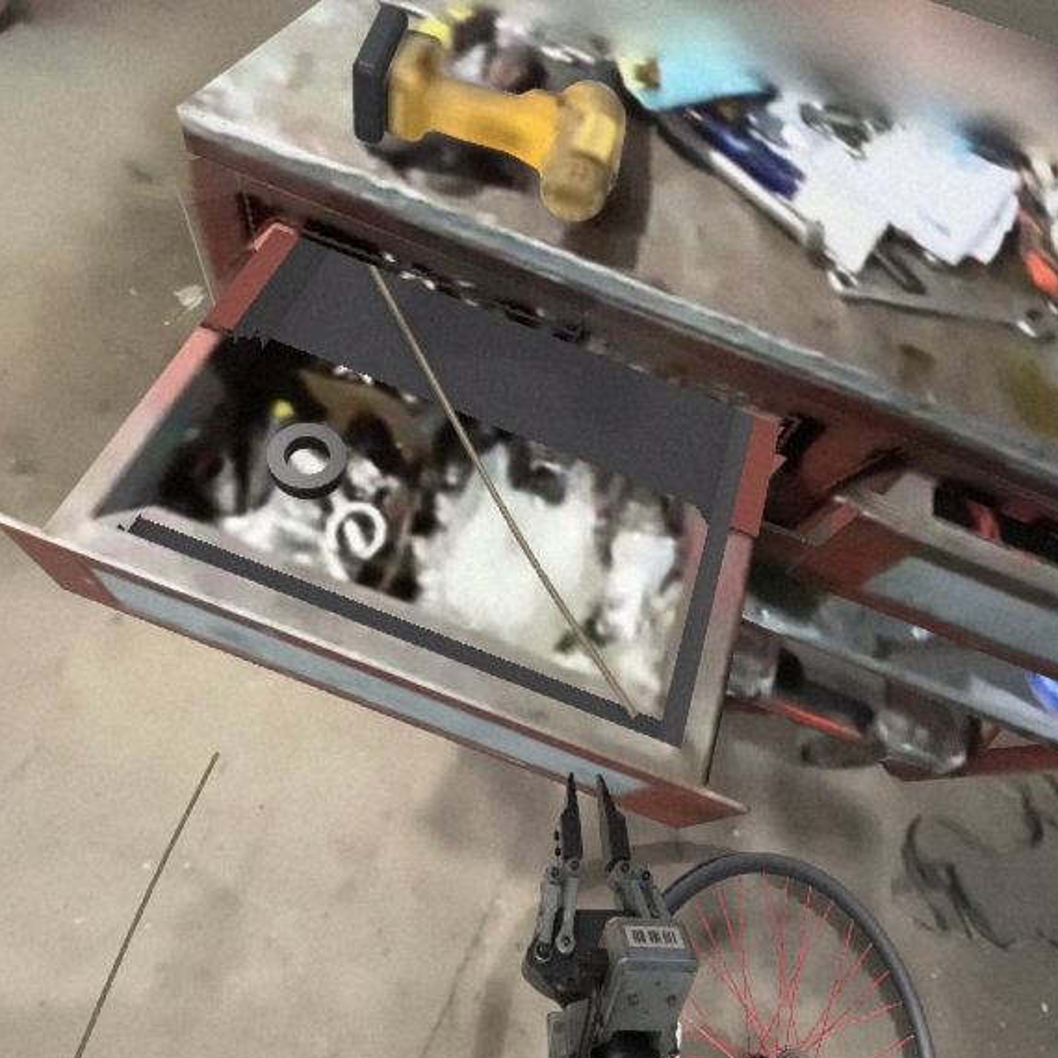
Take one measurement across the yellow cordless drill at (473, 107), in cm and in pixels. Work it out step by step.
Real size ≈ 19.2 cm
Endpoints: (354, 61), (619, 165)
Size in the image = sqrt((619 - 354)^2 + (165 - 61)^2) = 285 px
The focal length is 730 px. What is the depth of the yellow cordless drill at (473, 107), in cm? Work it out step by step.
Depth = focal length * real size / size in the image = 730 * 19.2 / 285 = 49.2 cm
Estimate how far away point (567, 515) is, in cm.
58.8
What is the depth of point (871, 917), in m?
1.176
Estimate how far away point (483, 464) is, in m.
0.595
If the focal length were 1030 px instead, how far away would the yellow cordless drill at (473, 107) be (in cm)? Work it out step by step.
Depth = focal length * real size / size in the image = 1030 * 19.2 / 285 = 69.4 cm
